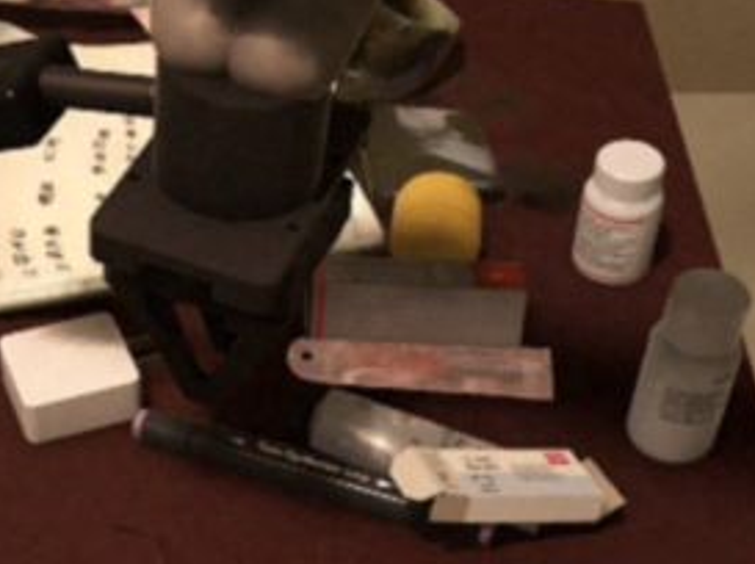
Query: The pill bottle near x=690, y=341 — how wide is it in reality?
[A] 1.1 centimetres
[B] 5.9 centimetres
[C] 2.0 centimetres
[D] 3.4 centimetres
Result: [D]
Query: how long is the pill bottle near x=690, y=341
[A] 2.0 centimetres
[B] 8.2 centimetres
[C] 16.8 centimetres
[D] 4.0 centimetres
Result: [B]
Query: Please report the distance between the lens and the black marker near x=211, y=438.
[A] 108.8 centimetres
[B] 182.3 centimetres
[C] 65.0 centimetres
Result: [C]
